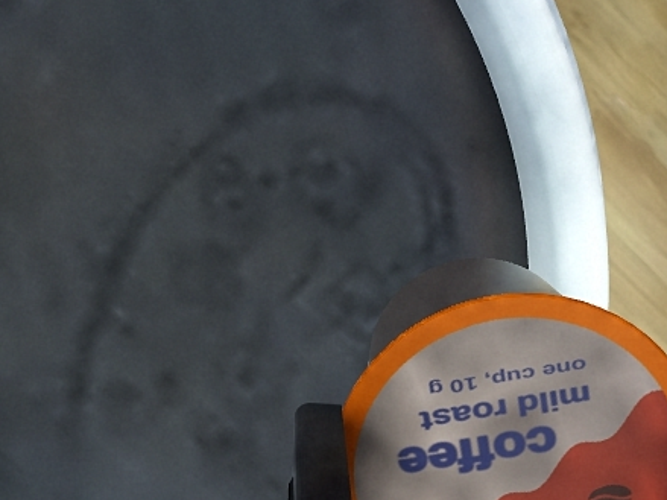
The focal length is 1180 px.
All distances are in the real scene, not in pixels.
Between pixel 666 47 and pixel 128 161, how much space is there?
239 mm

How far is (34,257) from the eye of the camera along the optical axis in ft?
0.829

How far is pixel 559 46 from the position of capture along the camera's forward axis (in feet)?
0.757

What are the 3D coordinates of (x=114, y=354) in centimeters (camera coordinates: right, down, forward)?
(-4.8, 2.3, 25.9)

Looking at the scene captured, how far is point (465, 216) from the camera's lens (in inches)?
9.90

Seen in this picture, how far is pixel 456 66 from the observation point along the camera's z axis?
24.3cm

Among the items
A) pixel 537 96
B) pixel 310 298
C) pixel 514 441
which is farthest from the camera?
pixel 310 298

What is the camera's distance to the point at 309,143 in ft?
0.810

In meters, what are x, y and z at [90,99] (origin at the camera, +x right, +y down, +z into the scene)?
(-0.050, -0.031, 0.244)

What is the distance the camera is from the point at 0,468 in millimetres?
266

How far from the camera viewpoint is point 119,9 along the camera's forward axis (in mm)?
239

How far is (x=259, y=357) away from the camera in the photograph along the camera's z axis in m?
0.259

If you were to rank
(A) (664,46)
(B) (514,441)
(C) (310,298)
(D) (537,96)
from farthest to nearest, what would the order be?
(A) (664,46), (C) (310,298), (D) (537,96), (B) (514,441)

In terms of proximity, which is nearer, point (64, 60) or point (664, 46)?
point (64, 60)

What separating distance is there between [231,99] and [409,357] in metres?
0.102

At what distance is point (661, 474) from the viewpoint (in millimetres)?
163

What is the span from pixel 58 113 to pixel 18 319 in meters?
0.047

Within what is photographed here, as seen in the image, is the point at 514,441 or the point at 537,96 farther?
the point at 537,96

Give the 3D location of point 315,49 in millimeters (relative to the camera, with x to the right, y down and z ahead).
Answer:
(-4, -41, 242)

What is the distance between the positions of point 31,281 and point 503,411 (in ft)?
0.426

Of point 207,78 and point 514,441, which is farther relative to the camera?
point 207,78

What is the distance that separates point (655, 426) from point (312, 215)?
106 millimetres

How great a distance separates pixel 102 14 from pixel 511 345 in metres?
0.123
